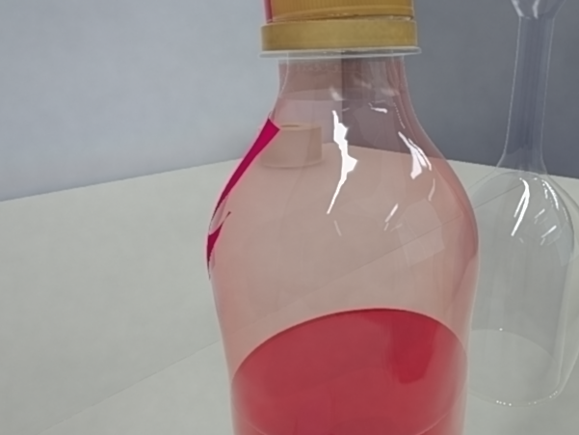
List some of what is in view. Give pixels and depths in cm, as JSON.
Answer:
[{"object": "wine glass", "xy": [532, 327], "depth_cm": 14.9}]

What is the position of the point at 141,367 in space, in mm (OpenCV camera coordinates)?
(-68, 71, 226)

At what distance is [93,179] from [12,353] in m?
0.38

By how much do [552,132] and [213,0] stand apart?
0.54 m

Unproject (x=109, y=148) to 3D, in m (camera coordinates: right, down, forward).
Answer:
(-0.222, -0.092, 0.599)

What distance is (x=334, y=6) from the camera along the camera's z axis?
7.0 centimetres

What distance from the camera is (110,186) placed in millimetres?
569

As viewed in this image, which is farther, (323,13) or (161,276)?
(161,276)

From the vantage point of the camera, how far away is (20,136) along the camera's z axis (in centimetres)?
54.0

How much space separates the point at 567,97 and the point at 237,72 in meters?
0.50

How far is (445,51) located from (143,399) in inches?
26.18

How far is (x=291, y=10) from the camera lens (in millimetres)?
74

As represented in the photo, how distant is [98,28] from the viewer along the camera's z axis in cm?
55.8

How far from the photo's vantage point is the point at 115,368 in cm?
22.7

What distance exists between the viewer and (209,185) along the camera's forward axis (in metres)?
0.55

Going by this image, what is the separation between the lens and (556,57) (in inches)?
21.64

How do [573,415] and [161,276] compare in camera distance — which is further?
[161,276]

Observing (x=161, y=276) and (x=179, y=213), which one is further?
(x=179, y=213)
